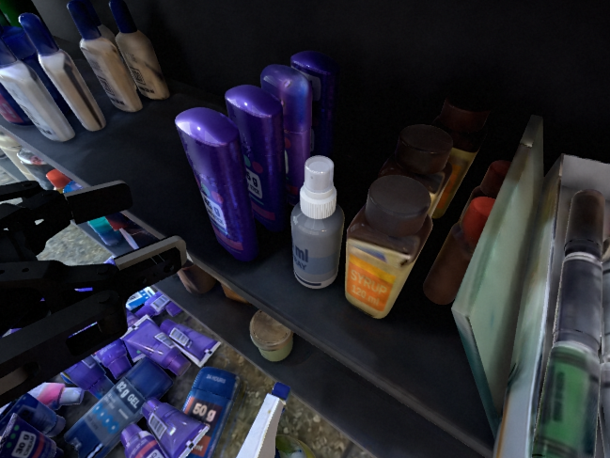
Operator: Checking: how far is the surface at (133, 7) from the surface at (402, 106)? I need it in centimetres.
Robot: 45.8
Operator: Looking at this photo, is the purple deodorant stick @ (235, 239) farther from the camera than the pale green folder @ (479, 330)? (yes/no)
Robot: Yes.
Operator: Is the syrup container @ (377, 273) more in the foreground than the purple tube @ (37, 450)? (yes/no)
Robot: Yes.
